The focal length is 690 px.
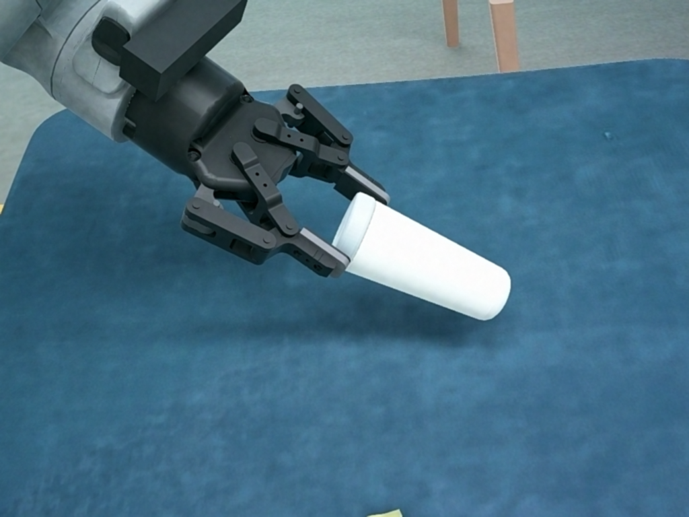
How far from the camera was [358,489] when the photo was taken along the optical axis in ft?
1.483

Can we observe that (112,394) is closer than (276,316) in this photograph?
Yes

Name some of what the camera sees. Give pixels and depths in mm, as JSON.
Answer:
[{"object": "white container", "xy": [389, 240], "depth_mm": 450}]

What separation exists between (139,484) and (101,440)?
0.047 meters

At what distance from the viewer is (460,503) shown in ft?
1.447

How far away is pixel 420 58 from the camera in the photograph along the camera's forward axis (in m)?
2.013

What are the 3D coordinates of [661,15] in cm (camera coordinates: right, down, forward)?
(94.0, -71.9, 205.8)

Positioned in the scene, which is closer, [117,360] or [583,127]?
[117,360]

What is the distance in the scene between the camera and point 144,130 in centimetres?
43.7

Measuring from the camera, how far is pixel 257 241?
42.7 centimetres

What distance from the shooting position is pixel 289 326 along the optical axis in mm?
538

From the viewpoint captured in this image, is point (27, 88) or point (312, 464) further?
point (27, 88)

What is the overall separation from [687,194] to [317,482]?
39.5cm

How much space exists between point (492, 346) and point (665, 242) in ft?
0.580

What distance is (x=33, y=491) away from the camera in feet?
1.533

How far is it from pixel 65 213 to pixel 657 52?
5.957ft

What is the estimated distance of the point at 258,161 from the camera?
1.460ft

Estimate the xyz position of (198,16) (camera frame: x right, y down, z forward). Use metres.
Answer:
(-0.084, -0.140, 0.401)
